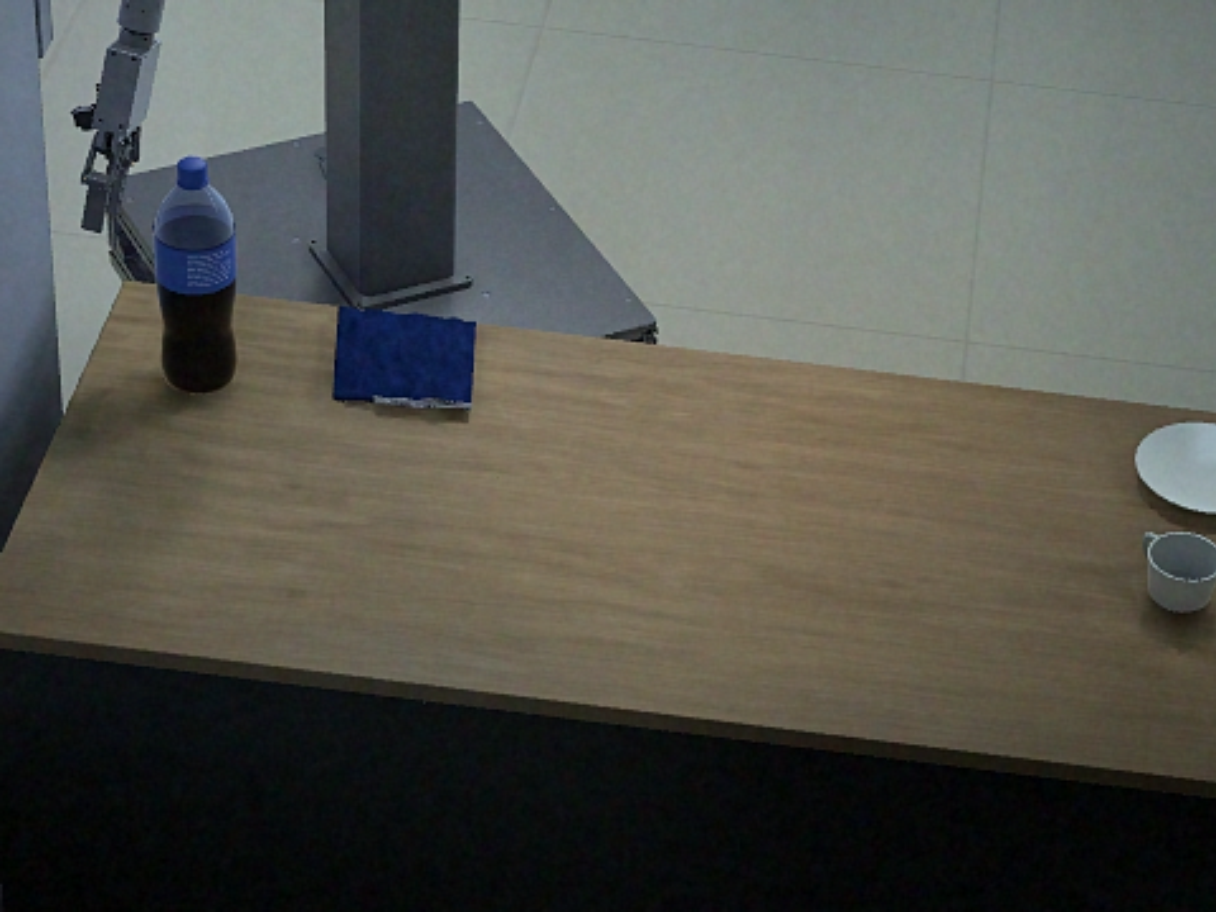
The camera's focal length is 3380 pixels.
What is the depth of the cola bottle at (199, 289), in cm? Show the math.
Physical size ≈ 8.2 cm
Endpoints: (157, 290), (235, 289)
Apparent size = sqrt((235 - 157)^2 + (290 - 289)^2) = 78 px
Depth = focal length * physical size / apparent size = 3380 * 8.2 / 78 = 355.3 cm
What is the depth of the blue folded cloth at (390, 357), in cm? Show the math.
Physical size ≈ 15.3 cm
Endpoints: (335, 354), (473, 363)
Apparent size = sqrt((473 - 335)^2 + (363 - 354)^2) = 138 px
Depth = focal length * physical size / apparent size = 3380 * 15.3 / 138 = 374.7 cm
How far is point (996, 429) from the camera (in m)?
3.74
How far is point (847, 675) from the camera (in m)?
3.39
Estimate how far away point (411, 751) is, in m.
3.40
